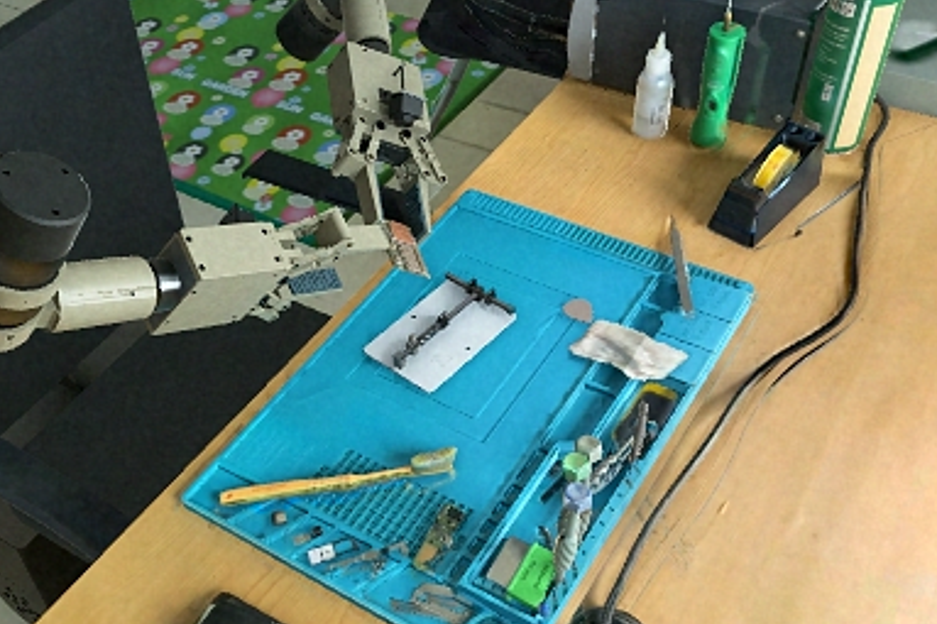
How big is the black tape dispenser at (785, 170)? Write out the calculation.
Real size ~ 14.0 cm
Edge pixels: (723, 237), (822, 132)
Apparent size = sqrt((822 - 723)**2 + (237 - 132)**2) = 144 px
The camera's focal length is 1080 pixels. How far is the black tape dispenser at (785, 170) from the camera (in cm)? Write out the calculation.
Depth = focal length * real size / apparent size = 1080 * 14.0 / 144 = 105.0 cm
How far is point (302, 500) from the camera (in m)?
0.855
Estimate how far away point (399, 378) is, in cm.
94.2
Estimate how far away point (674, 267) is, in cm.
100.5
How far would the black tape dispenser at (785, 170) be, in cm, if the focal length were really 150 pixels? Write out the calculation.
Depth = focal length * real size / apparent size = 150 * 14.0 / 144 = 14.6 cm
